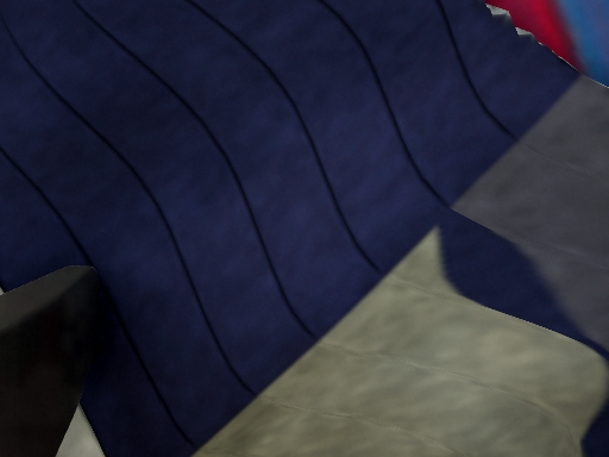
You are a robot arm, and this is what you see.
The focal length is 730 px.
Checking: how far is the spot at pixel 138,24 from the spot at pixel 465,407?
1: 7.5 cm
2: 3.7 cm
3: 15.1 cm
1
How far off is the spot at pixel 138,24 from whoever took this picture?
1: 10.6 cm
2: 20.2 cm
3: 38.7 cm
1
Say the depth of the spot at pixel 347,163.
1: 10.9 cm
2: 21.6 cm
1
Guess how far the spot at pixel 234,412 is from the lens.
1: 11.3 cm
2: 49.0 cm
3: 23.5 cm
1
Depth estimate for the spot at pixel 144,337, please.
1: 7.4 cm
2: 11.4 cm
2
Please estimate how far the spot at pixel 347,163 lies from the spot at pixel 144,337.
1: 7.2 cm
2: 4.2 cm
2
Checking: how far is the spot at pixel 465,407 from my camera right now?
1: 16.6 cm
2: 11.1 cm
2
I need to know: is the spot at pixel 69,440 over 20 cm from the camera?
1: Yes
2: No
2
